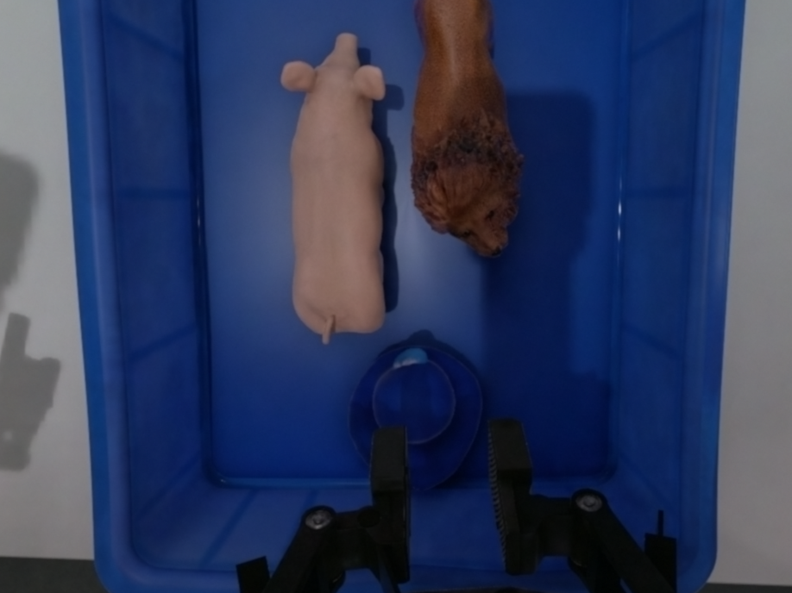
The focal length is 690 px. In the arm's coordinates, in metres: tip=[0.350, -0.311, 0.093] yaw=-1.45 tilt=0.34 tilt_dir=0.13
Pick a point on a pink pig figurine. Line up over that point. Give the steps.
Pink pig figurine: pixel (353, 184)
Where the gripper would land: (442, 398)
Offset right in the picture ~ -0.024 m
Offset up in the picture ~ 0.069 m
Picture right, in the arm's axes = (cos(yaw), sin(yaw)) = (cos(-1.45), sin(-1.45)) = (0.121, -0.993)
Picture up, in the arm's axes = (-sin(yaw), cos(yaw)) = (0.993, 0.121)
Move = offset right * picture right + offset up * picture up = -0.024 * (0.121, -0.993) + 0.069 * (0.993, 0.121) = (0.066, 0.032) m
Target = tip + move = (0.350, -0.311) + (0.066, 0.032) = (0.416, -0.279) m
Distance to move = sqrt(0.066**2 + 0.032**2) = 0.073 m
Lined up before moving (within 0.02 m)? 0.073 >= 0.02, so no
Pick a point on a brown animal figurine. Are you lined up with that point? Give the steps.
Brown animal figurine: pixel (459, 201)
Where the gripper would land: (442, 398)
Offset right in the picture ~ 0.007 m
Offset up in the picture ~ 0.063 m
Picture right, in the arm's axes = (cos(yaw), sin(yaw)) = (cos(-1.45), sin(-1.45)) = (0.121, -0.993)
Picture up, in the arm's axes = (-sin(yaw), cos(yaw)) = (0.993, 0.121)
Move = offset right * picture right + offset up * picture up = 0.007 * (0.121, -0.993) + 0.063 * (0.993, 0.121) = (0.063, 0.001) m
Target = tip + move = (0.350, -0.311) + (0.063, 0.001) = (0.413, -0.310) m
Distance to move = sqrt(0.063**2 + 0.001**2) = 0.063 m
Lined up (within 0.02 m)? 0.063 >= 0.02, so no
